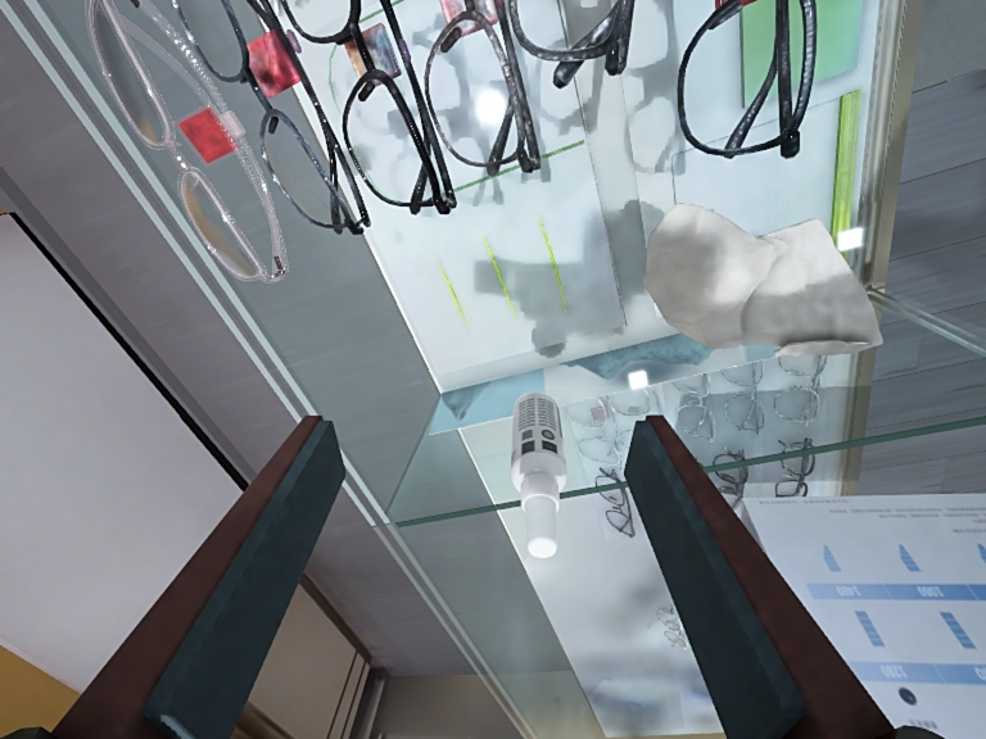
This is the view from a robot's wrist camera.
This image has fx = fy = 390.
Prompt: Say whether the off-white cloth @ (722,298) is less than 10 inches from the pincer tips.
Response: Yes.

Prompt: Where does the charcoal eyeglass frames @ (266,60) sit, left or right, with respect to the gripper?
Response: Left.

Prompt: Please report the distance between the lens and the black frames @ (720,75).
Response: 6.6 inches.

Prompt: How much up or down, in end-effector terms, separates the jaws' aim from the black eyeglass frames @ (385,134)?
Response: Up: 2.9 inches.

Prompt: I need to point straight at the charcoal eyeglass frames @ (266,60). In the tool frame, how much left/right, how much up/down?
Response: Left: 4.2 inches / up: 4.1 inches.

